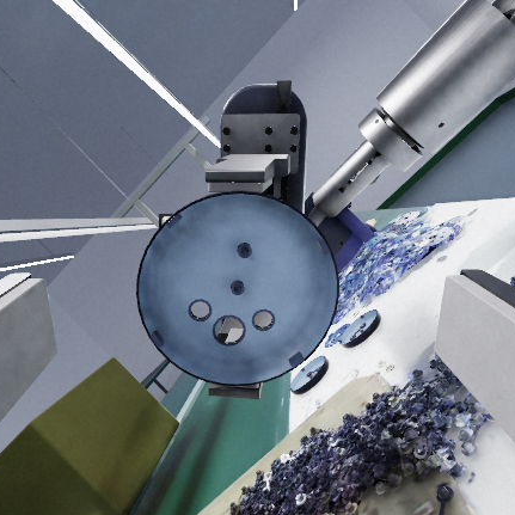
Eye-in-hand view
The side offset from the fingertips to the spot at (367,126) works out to 109 mm to the right.
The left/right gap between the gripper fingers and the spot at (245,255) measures 1 mm to the right.
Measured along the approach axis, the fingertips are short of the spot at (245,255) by 54 mm.
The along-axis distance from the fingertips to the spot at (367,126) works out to 318 mm.
